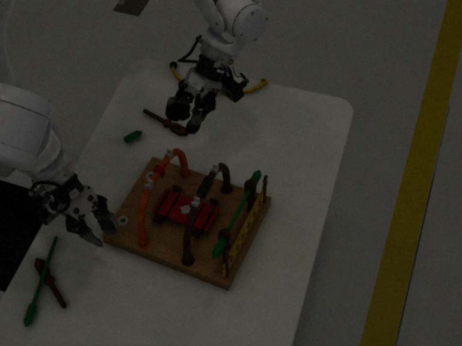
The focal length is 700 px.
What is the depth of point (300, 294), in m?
1.442
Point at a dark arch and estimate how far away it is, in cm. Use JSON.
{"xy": [206, 185], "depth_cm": 140.3}
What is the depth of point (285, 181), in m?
1.619
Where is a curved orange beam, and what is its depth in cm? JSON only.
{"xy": [142, 232], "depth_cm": 144.8}
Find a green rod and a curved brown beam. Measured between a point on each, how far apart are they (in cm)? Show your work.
Green rod: pixel (27, 322), depth ≈ 140.5 cm
Curved brown beam: pixel (185, 247), depth ≈ 141.6 cm
Difference in the image plane ≈ 34.9 cm
Depth difference = 141.6 − 140.5 = 1.1 cm
Total distance = √(difference in the image plane² + depth difference²) = √(34.9² + 1.1²) = 34.9 cm
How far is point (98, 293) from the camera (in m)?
1.456
